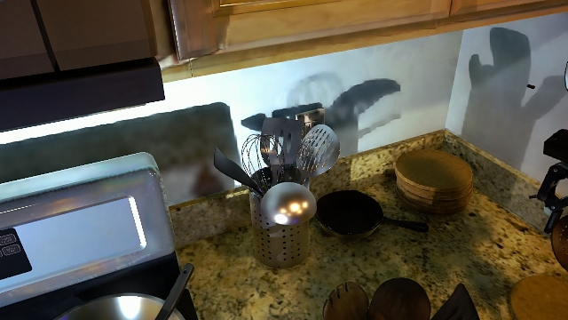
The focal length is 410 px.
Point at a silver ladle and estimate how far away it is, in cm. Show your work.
Location: (288, 207)
Opposite edges: (260, 203), (315, 203)
Span in the image = 315 − 260 = 55 px
Physical span ≈ 8.9 cm
Depth = focal length × physical span / span in the image = 410 × 8.9 / 55 = 66.3 cm
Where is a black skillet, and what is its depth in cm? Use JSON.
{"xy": [361, 212], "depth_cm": 97.9}
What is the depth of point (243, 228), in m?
0.954
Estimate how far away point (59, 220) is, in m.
0.618
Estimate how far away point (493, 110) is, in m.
0.965
